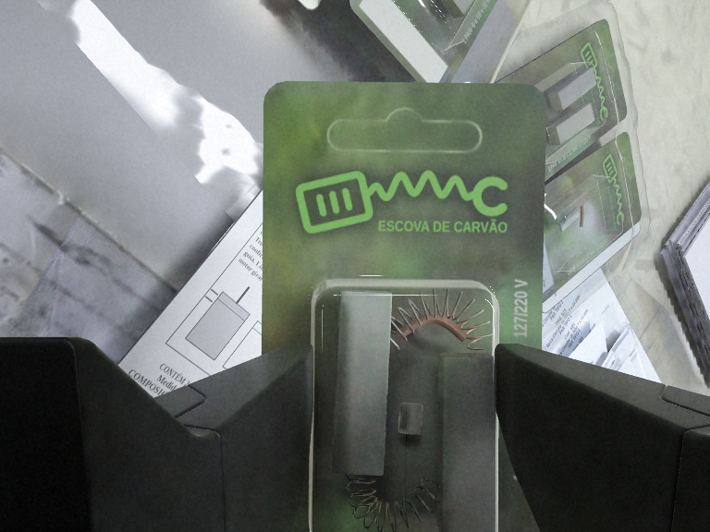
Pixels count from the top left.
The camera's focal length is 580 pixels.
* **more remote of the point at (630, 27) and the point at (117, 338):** the point at (630, 27)
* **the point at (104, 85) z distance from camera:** 18.6 cm
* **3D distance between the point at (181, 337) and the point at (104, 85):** 8.5 cm
